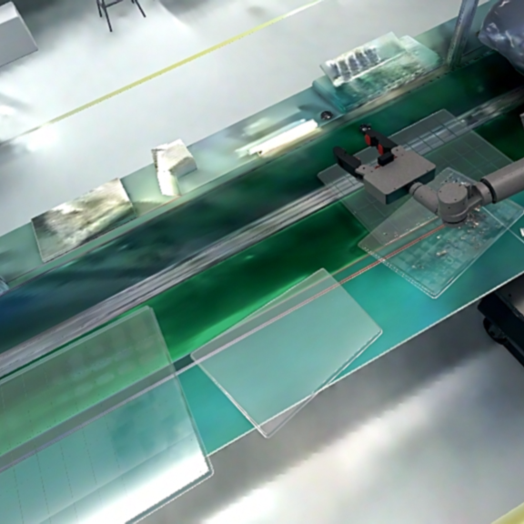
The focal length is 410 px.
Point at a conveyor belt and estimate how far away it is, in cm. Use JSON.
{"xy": [70, 287], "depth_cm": 143.1}
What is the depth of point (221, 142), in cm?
169.0
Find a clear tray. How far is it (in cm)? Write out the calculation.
Pixel: (282, 362)
Edge pixels: (228, 397), (344, 289)
Apparent size = sqrt((344 - 228)^2 + (397 - 289)^2) = 158 px
Physical size: about 45.9 cm
Distance = focal length * physical size / apparent size = 410 * 45.9 / 158 = 119.1 cm
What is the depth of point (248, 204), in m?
1.497
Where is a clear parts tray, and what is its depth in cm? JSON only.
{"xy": [423, 229], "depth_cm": 130.9}
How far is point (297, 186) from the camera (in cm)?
150.4
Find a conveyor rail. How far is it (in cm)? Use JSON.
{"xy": [63, 331], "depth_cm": 133.9}
